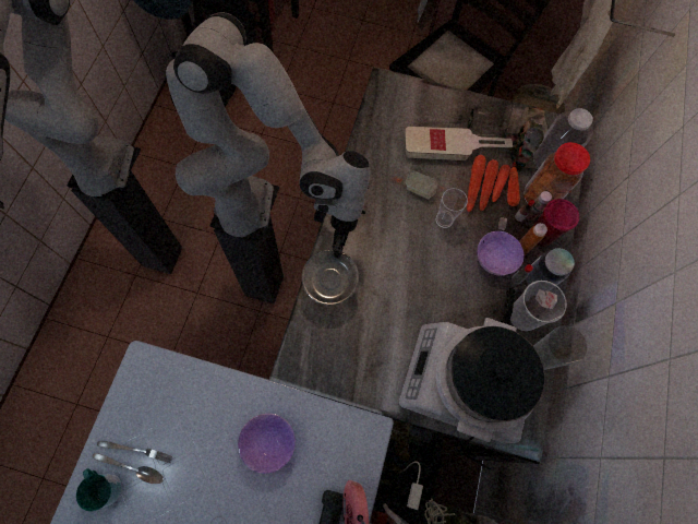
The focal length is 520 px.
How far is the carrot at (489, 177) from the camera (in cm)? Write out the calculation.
Actual span ~ 18.0 cm
Opposite edges: (479, 209), (495, 160)
Span in pixels = sqrt((495 - 479)**2 + (209 - 160)**2) = 52 px
Distance = focal length * actual span / span in pixels = 520 * 18.0 / 52 = 180.0 cm
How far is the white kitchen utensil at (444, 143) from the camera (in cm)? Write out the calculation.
Actual span ~ 36.7 cm
Opposite edges: (405, 142), (512, 146)
Span in pixels = sqrt((512 - 405)**2 + (146 - 142)**2) = 107 px
Distance = focal length * actual span / span in pixels = 520 * 36.7 / 107 = 178.4 cm
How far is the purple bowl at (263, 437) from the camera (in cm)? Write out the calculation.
Actual span ~ 15.2 cm
Opposite edges: (266, 414), (266, 473)
Span in pixels = 473 - 414 = 59 px
Distance = focal length * actual span / span in pixels = 520 * 15.2 / 59 = 134.0 cm
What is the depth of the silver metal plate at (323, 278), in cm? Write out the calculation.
Actual span ~ 16.7 cm
Opposite edges: (302, 277), (358, 277)
Span in pixels = 358 - 302 = 56 px
Distance = focal length * actual span / span in pixels = 520 * 16.7 / 56 = 155.1 cm
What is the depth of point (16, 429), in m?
2.144
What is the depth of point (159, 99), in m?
2.741
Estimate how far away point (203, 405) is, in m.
1.483
